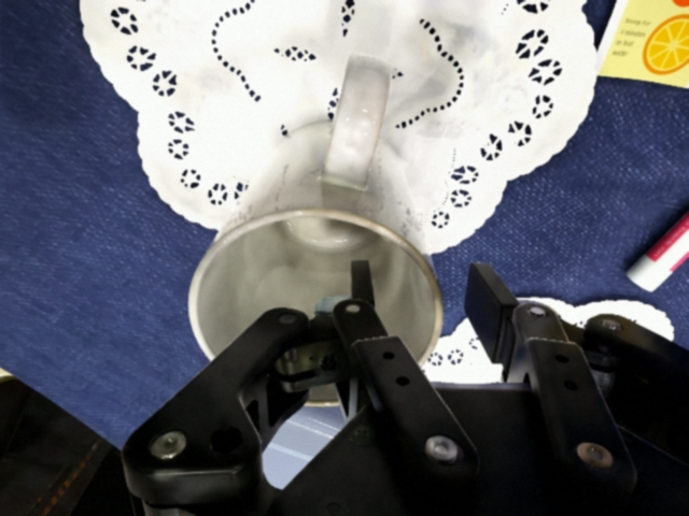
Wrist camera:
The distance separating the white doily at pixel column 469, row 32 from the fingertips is 5.0 inches.
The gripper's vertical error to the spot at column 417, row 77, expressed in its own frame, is 3.0 inches up.
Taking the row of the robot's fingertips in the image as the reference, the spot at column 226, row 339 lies below it.
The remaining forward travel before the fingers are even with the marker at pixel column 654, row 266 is 3.4 inches.
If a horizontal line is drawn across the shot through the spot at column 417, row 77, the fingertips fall below it.
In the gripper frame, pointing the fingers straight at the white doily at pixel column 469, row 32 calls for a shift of 1.2 inches right and 3.8 inches up.
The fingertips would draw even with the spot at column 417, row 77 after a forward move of 3.3 inches.
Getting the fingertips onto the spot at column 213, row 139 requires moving 4.1 inches left, 1.8 inches up and 3.7 inches forward.
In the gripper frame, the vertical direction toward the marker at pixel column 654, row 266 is down.
